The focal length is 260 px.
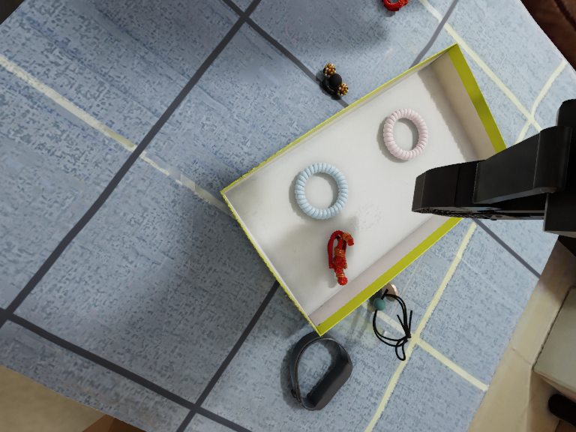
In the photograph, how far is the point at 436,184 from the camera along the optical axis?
173 millimetres

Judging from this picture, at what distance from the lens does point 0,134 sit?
0.201 metres

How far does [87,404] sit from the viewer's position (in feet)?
0.708

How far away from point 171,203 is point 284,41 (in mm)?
191

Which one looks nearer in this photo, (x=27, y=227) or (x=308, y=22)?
(x=27, y=227)

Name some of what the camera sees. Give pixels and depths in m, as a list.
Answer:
- black hair tie (391,293): 0.270 m
- black fitness band (329,391): 0.253 m
- red braided bracelet (340,256): 0.257 m
- blue spiral hair tie (334,172): 0.261 m
- pink spiral hair tie (387,127): 0.278 m

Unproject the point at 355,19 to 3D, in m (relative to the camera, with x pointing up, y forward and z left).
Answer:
(0.210, 0.280, -0.072)

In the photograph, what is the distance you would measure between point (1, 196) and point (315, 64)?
29.1 centimetres

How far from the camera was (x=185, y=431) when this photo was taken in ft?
0.772

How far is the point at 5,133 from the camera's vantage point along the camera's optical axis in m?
0.202

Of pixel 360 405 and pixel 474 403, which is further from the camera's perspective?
pixel 474 403

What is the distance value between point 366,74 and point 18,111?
12.29 inches

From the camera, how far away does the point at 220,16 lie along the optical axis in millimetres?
243

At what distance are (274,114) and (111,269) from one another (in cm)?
20.1

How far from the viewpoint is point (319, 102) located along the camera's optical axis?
269 millimetres

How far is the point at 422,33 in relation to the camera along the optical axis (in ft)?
0.988

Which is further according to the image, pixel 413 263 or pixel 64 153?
pixel 413 263

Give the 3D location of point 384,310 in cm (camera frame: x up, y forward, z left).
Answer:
(-10.5, 28.9, -10.6)
